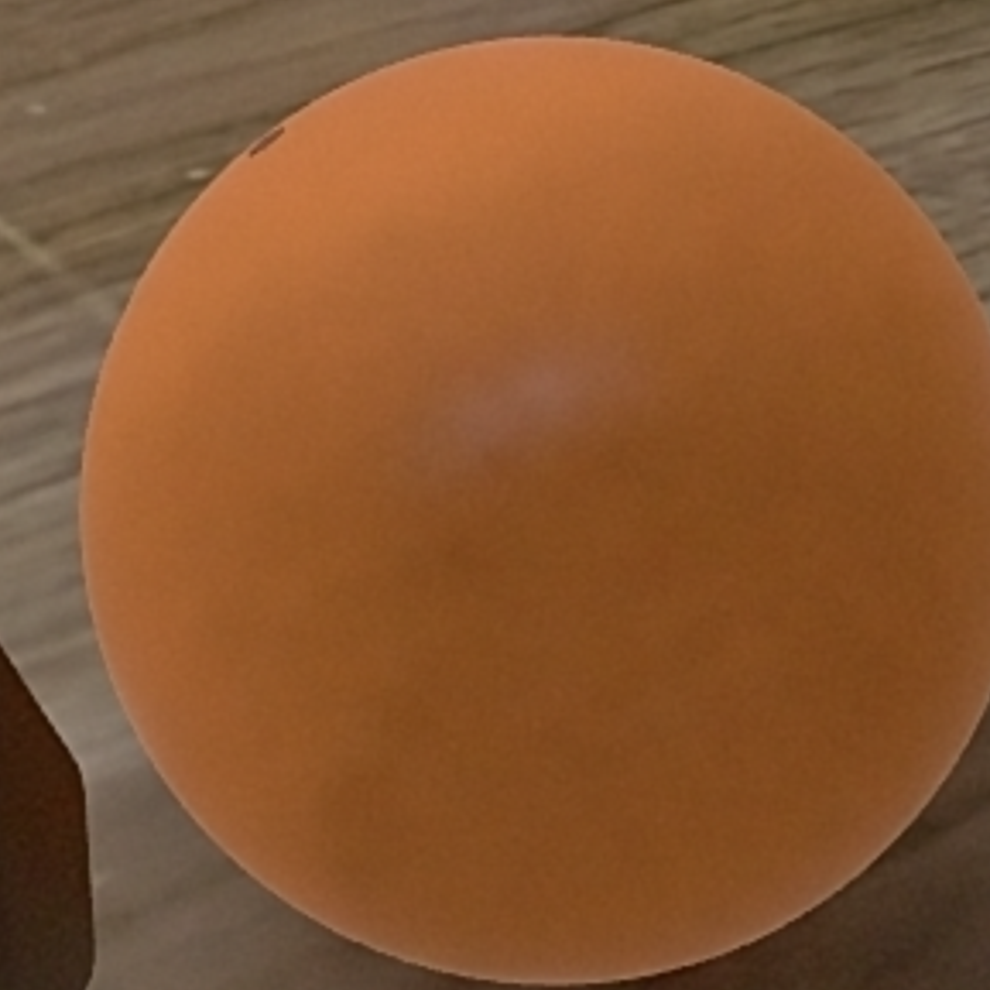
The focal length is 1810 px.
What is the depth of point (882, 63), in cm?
23.1
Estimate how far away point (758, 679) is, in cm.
11.5
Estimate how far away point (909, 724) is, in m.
0.12
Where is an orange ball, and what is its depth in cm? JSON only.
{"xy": [498, 409], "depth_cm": 11.1}
